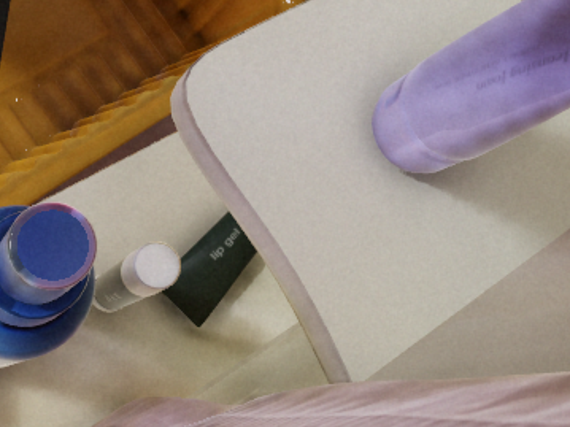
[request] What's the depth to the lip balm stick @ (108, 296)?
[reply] 11 inches or so.
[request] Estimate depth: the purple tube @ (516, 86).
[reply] The depth is 7 inches.
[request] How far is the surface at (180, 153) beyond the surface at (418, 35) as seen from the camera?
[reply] About 4 inches.
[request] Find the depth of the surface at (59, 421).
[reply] Maybe 12 inches.
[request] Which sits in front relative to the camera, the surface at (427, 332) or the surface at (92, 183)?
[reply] The surface at (427, 332) is nearer the lens.
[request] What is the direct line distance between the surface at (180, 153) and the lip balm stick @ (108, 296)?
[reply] About 3 inches.
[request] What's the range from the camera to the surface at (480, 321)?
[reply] About 8 inches.
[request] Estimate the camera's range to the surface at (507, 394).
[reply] The depth is 4 inches.
